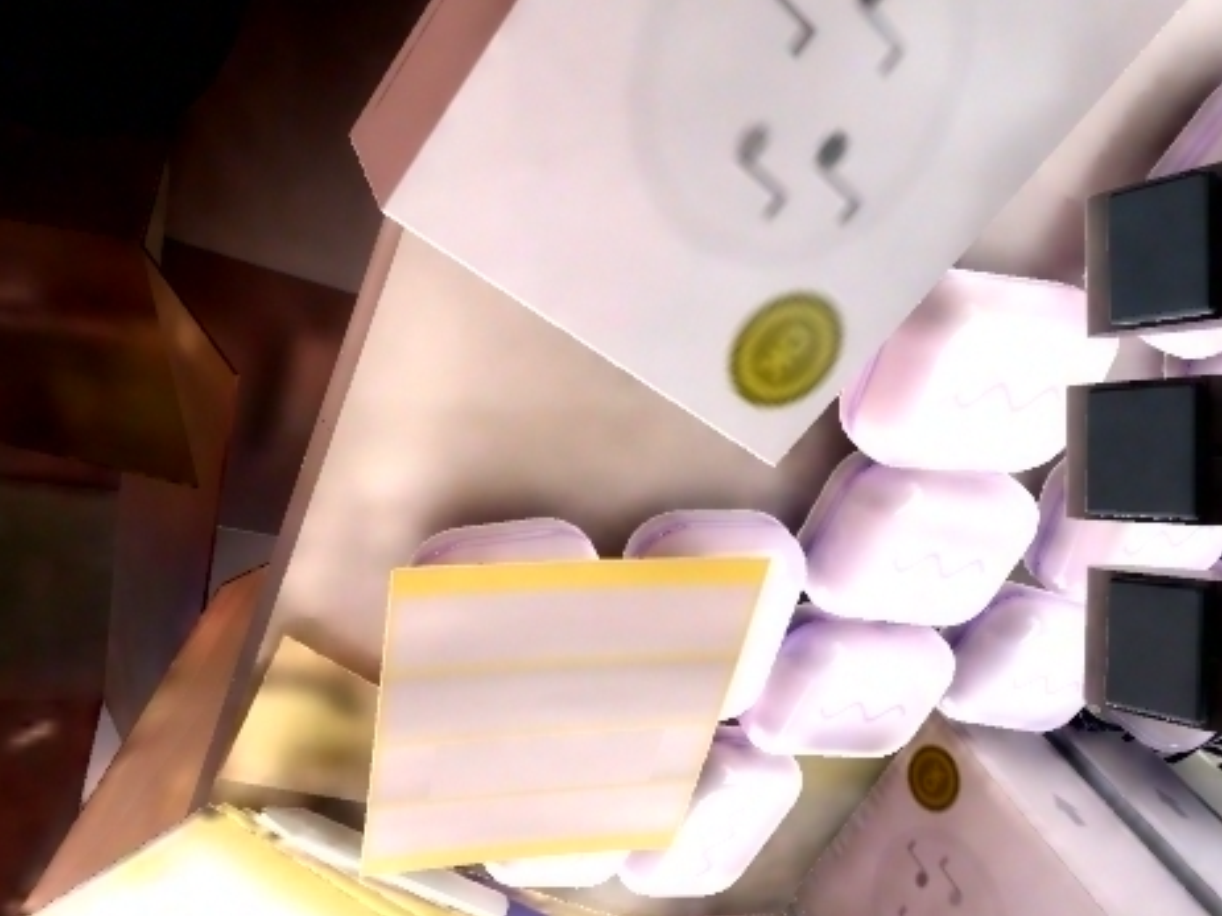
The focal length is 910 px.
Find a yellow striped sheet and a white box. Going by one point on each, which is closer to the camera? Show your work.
Yellow striped sheet: pixel (545, 679), depth ≈ 21.8 cm
White box: pixel (737, 48), depth ≈ 12.8 cm
Depths: 12.8 < 21.8
Closer: white box
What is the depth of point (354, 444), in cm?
19.8
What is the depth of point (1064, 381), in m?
0.21
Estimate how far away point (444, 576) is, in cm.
19.3
